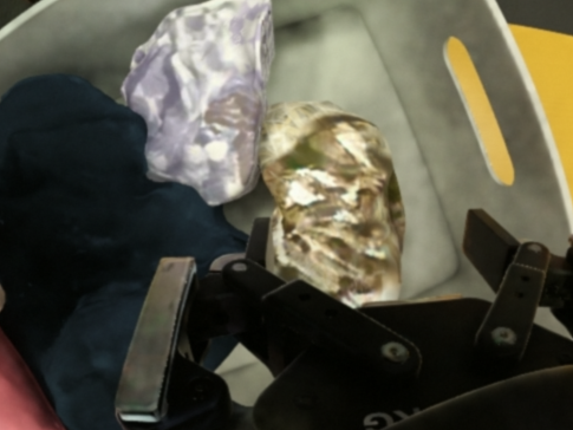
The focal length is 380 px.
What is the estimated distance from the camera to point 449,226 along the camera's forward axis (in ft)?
1.03

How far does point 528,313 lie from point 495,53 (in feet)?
0.48

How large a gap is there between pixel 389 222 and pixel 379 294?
4.8 centimetres

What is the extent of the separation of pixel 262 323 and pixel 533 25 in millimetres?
1441

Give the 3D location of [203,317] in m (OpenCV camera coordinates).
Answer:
(-0.026, 0.031, 0.112)

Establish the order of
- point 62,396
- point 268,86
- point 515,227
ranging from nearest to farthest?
1. point 62,396
2. point 515,227
3. point 268,86

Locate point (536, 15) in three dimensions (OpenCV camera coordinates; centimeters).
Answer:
(89.4, -71.5, 101.5)

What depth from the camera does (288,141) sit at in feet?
0.76

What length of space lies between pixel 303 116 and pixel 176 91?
80mm

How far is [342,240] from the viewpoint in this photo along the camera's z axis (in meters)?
0.23

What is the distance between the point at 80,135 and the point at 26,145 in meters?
0.03

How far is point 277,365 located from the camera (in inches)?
4.05

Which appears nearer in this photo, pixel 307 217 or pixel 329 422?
pixel 329 422

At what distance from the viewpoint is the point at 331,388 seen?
73 millimetres

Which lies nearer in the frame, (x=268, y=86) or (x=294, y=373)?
(x=294, y=373)

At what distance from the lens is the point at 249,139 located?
211 mm

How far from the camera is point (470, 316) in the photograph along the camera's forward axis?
8.9 cm

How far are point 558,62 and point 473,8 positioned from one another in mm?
248

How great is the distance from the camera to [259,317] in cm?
11.8

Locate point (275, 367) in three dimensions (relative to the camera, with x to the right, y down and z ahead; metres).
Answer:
(-0.003, 0.044, 0.104)

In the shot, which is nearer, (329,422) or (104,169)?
(329,422)

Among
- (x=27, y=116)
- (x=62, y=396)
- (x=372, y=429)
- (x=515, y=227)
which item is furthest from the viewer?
(x=515, y=227)

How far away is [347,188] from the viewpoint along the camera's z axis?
22.9 centimetres
